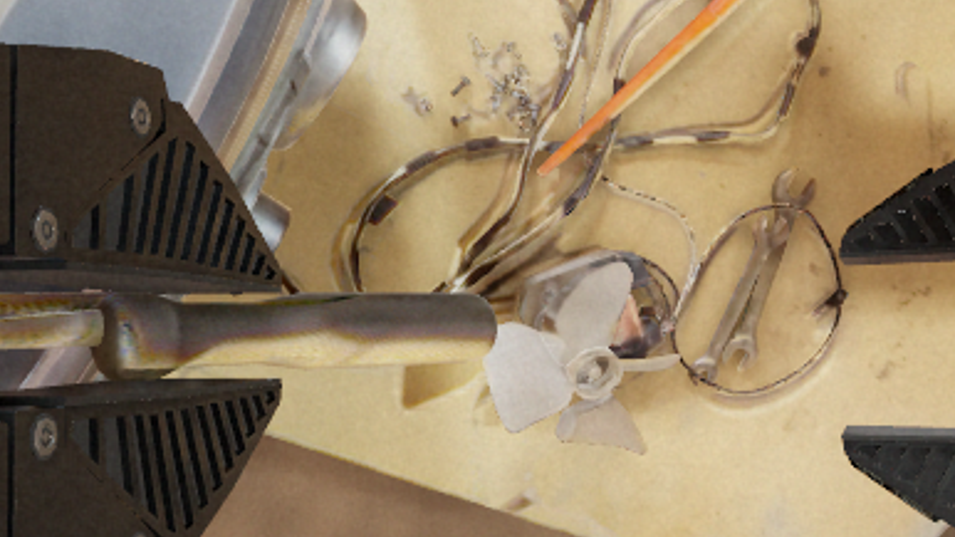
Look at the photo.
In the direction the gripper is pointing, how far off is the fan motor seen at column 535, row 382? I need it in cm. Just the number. 37.8
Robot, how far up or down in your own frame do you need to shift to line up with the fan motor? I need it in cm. down by 2.2
